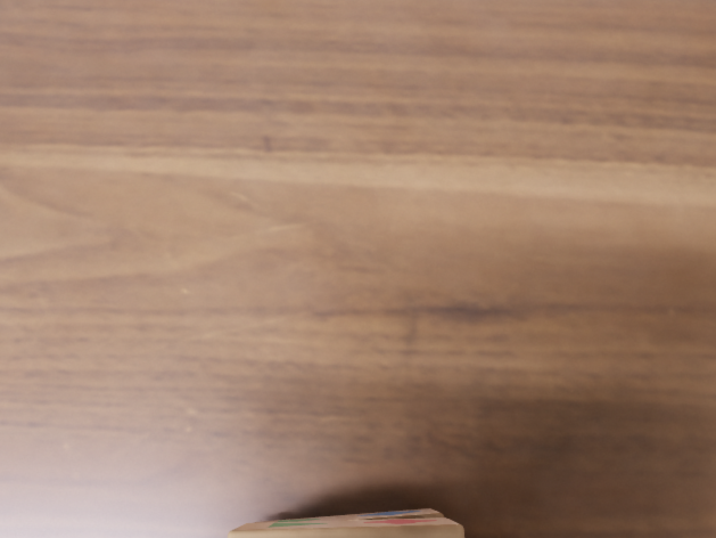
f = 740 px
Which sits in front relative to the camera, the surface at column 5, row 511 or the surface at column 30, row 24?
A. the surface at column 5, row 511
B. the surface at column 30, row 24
A
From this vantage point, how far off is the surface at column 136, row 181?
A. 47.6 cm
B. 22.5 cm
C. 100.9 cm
B
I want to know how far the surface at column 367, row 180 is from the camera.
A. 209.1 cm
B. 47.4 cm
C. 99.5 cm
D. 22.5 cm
D
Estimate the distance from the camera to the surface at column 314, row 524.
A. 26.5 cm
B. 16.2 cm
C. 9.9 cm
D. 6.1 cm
B
